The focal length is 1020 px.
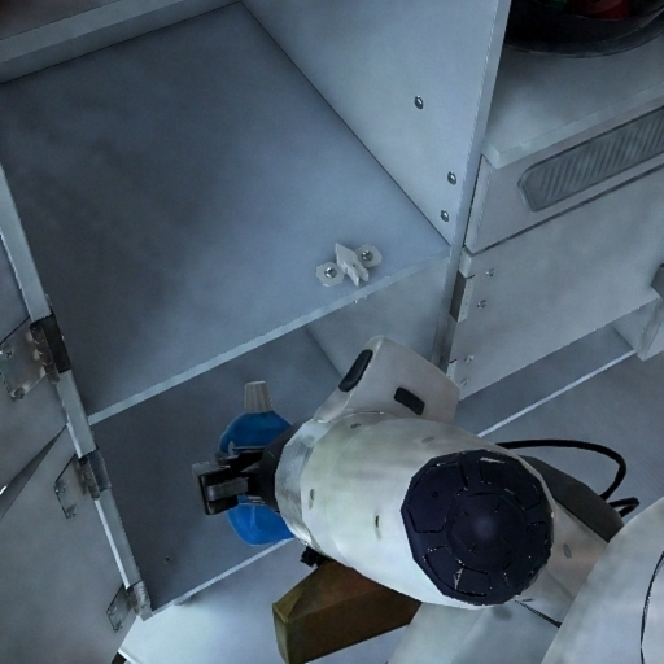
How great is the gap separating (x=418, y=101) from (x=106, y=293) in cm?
21.0

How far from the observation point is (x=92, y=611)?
2.255ft

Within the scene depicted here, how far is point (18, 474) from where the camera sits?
529 mm

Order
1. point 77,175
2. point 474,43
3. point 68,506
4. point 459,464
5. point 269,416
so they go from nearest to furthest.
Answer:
point 459,464 < point 474,43 < point 68,506 < point 77,175 < point 269,416

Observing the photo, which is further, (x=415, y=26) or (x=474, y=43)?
(x=415, y=26)

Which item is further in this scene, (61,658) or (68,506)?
(61,658)

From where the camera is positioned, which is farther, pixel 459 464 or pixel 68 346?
pixel 68 346

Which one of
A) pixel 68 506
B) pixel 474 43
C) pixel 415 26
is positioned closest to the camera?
pixel 474 43

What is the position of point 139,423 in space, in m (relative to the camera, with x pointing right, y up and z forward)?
(-0.165, -0.078, 0.875)

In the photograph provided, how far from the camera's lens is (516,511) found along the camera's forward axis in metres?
0.46

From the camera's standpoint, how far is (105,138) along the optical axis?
664mm

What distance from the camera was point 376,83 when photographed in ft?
2.02

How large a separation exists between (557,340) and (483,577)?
0.37 metres

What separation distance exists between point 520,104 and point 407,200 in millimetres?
102

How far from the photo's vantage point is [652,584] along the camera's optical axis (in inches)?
11.45

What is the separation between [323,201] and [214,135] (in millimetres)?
92

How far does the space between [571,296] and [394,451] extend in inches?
12.34

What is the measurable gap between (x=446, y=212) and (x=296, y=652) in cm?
27.6

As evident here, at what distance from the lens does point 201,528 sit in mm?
820

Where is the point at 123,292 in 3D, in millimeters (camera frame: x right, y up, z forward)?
(-121, 23, 592)

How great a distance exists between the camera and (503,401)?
2.937 feet

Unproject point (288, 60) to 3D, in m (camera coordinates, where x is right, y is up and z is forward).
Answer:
(-0.030, 0.190, 0.713)

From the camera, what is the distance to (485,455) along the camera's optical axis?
1.504ft
